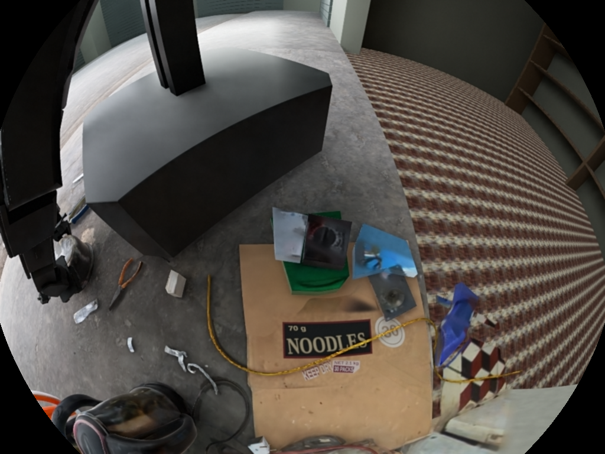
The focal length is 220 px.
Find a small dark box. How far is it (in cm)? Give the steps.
Pixel: (321, 237)
Opposite edges: (321, 267), (330, 217)
Span in pixels = √((330 − 321)² + (267 − 217)²) = 51 px
True span ≈ 10.6 cm
Distance from the camera = focal length × true span / span in pixels = 220 × 10.6 / 51 = 45.7 cm
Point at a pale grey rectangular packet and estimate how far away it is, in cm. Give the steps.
Pixel: (290, 231)
Opposite edges: (282, 260), (290, 211)
Span in pixels = √((290 − 282)² + (260 − 211)²) = 50 px
True span ≈ 10.5 cm
Distance from the camera = focal length × true span / span in pixels = 220 × 10.5 / 50 = 46.2 cm
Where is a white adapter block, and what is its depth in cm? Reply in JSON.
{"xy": [174, 285], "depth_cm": 39.2}
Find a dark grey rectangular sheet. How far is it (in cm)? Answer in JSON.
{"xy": [388, 298], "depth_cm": 42.4}
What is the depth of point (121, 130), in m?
0.33
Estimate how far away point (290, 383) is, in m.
0.35
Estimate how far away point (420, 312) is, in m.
0.43
